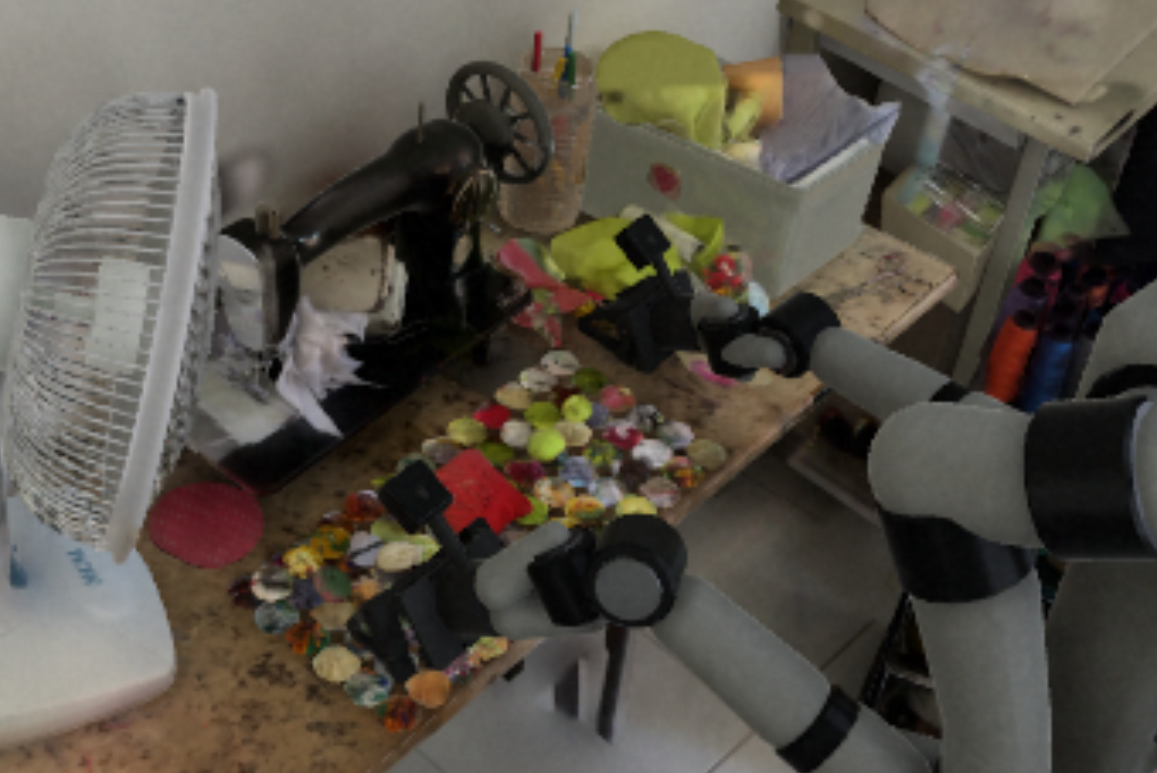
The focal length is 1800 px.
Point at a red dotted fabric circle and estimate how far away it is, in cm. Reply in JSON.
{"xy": [202, 526], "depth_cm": 160.7}
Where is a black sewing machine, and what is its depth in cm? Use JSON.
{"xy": [416, 195], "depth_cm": 166.8}
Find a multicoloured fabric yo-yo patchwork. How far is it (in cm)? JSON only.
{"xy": [678, 471], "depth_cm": 166.8}
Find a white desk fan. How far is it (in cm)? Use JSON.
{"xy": [11, 601], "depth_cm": 145.7}
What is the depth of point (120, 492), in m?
1.23
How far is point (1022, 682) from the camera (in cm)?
113.7
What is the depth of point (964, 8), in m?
2.19
